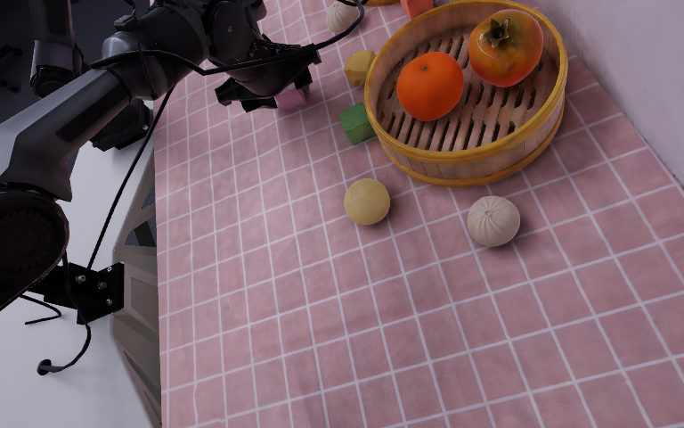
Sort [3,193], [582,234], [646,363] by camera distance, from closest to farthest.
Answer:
[3,193]
[646,363]
[582,234]

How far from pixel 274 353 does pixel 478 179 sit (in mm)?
299

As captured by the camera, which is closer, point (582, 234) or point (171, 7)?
point (171, 7)

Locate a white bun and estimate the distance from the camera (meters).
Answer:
(489, 213), 0.427 meters

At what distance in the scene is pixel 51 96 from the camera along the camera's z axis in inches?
12.30

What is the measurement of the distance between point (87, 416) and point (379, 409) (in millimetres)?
390

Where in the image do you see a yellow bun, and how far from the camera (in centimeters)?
(364,192), 48.9 centimeters

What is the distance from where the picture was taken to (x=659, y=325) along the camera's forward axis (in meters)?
0.373

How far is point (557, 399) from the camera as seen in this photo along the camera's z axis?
14.85 inches

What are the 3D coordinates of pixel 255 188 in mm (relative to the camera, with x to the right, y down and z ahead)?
(-121, -35, 600)

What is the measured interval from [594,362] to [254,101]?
48.0 centimetres

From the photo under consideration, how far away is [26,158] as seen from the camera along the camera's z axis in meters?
0.272

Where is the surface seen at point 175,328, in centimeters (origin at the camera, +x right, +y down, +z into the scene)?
(-21.3, 14.6, 55.1)

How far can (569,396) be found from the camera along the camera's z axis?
37.5 centimetres

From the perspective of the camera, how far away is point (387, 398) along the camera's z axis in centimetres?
42.7

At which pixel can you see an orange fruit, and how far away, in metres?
(430,91), 0.464 metres

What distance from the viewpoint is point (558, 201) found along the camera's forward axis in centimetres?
44.6

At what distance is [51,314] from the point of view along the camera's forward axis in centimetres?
65.2

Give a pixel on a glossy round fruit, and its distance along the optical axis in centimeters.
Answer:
[500,48], 43.8 centimeters

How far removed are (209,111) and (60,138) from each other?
424 mm

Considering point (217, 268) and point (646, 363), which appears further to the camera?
point (217, 268)
